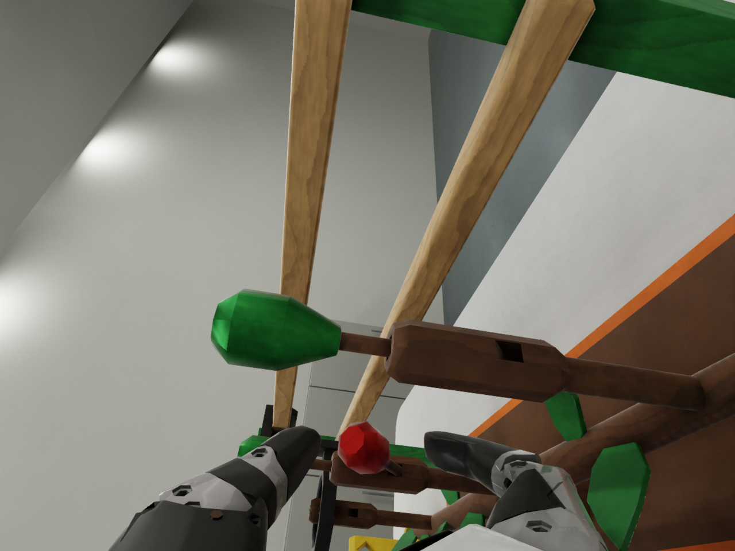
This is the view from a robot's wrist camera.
Point (352, 530) to the red teardrop-shaped bulb at (366, 458), how far? Report lengths in centimeters.
=> 189.6 centimetres
How far is the green tapered bulb at (283, 328) from point (495, 484)? Report lengths in centimeters.
=> 6.8 centimetres
Do you think the green tapered bulb at (283, 328) or the red teardrop-shaped bulb at (366, 458) is closer to the camera?
=> the green tapered bulb
